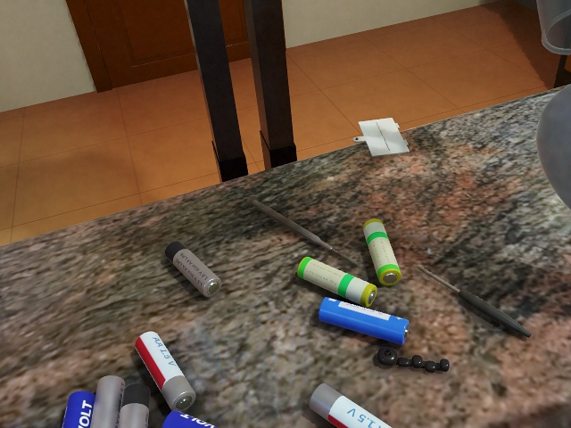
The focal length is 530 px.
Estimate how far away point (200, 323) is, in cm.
32.0
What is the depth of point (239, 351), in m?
0.30
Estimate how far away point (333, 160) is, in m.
0.44
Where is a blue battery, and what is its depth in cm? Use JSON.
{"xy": [391, 325], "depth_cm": 28.9}
